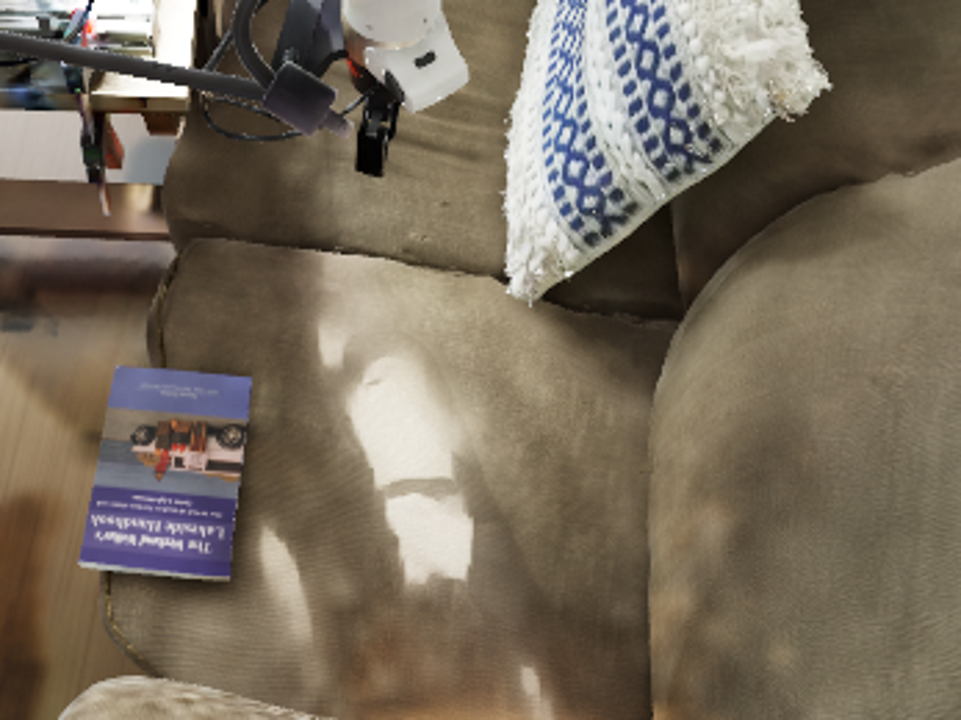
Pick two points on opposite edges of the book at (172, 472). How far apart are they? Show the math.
True span ≈ 15.6 cm
Opposite edges: (97, 464), (240, 481)
Apparent span = sqrt((240 - 97)^2 + (481 - 464)^2) = 144 px
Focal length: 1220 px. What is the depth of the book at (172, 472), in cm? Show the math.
Depth = focal length * true span / apparent span = 1220 * 15.6 / 144 = 132.2 cm
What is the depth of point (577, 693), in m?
1.244
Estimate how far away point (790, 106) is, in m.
1.090
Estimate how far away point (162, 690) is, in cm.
107.2
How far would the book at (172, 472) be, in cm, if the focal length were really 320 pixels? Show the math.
Depth = focal length * true span / apparent span = 320 * 15.6 / 144 = 34.7 cm
